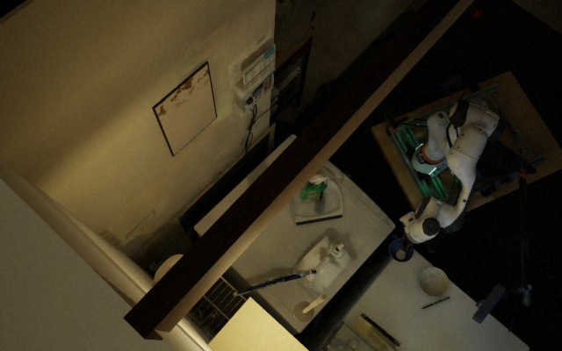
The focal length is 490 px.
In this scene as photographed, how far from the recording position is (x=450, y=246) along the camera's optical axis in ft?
11.043

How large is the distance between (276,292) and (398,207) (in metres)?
1.525

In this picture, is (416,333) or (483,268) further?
(483,268)

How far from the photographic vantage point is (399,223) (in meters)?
3.403

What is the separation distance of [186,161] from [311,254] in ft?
2.119

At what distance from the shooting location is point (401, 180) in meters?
2.602

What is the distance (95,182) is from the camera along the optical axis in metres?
1.515

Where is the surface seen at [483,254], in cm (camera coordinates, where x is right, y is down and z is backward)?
(138.6, 53.8, -335.8)

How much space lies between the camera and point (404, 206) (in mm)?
3444

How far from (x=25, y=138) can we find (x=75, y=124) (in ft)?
0.449

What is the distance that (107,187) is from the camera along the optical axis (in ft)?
5.238

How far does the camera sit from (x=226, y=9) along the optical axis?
1.414 meters

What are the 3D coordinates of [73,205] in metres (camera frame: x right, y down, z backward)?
(-0.638, 0.093, -1.506)

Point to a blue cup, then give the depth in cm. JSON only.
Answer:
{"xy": [393, 247], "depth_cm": 224.2}

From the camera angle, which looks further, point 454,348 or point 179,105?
point 454,348

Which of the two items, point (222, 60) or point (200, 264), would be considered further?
point (222, 60)

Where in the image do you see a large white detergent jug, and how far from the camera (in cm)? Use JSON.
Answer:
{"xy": [334, 258], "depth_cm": 205.8}

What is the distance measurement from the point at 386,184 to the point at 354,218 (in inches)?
48.55

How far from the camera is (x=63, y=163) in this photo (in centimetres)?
131.3
